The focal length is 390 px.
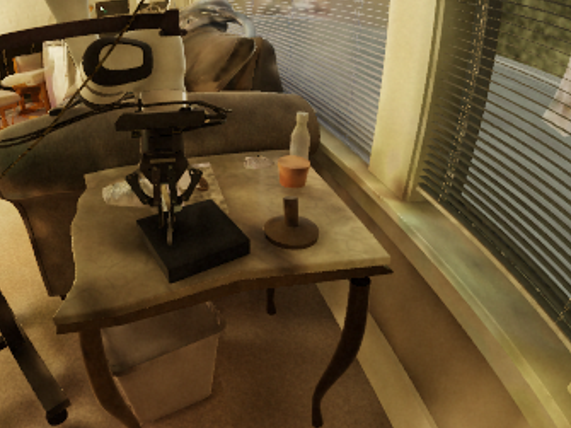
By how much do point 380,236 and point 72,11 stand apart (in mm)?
908

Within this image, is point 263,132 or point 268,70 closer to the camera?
point 263,132

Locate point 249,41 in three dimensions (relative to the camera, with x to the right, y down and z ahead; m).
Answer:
(-0.085, -0.495, 1.060)

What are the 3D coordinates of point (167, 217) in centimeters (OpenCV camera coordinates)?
(-20.9, 0.4, 68.2)

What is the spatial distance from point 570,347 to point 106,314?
734 millimetres

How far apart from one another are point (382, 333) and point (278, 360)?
0.337 meters

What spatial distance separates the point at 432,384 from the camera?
34.00 inches

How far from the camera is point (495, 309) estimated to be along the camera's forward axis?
0.624m

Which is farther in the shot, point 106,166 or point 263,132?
point 263,132

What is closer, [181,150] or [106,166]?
[181,150]

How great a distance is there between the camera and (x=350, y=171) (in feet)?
3.461

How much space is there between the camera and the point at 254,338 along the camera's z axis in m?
1.242

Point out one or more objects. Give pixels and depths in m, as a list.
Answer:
- brown stand [283,232]: 0.687 m
- black box [210,231]: 0.654 m

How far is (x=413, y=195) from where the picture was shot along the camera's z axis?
911mm

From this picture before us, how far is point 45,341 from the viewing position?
1.111 metres

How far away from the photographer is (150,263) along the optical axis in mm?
612

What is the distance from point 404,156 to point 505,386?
535mm

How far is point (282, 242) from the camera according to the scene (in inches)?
26.45
